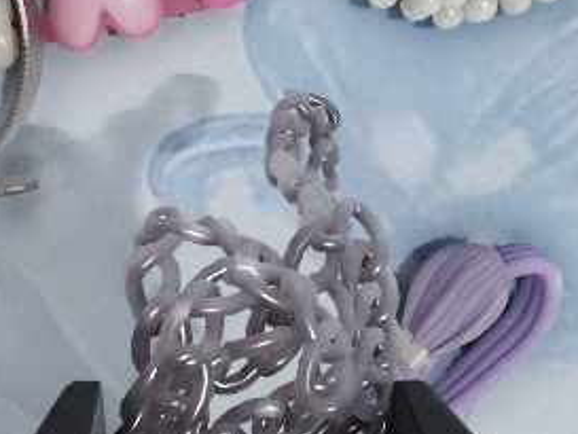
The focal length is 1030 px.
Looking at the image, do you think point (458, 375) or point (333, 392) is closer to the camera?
point (333, 392)

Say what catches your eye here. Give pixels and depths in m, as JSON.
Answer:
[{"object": "purple hair accessory", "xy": [462, 278], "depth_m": 0.205}]

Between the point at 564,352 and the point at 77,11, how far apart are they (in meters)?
0.13

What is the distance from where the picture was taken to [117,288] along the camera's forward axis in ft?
0.69

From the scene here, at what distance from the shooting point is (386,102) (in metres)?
0.21

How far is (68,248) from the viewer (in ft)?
0.69

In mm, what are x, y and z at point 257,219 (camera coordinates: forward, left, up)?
(214, 7, 0)

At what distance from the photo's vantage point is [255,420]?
0.329ft

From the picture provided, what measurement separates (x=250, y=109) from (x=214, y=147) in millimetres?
11

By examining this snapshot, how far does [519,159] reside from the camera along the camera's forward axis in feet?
0.70

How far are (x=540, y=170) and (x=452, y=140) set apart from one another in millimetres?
20

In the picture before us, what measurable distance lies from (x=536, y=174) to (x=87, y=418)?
147 millimetres

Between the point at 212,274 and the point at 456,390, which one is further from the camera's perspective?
the point at 456,390

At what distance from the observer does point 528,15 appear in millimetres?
204

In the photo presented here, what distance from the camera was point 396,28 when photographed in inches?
8.03

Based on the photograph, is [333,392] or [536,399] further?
[536,399]

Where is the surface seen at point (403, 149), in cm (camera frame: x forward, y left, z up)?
(21.1, -2.3, 1.4)

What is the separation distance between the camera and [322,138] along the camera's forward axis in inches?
5.76
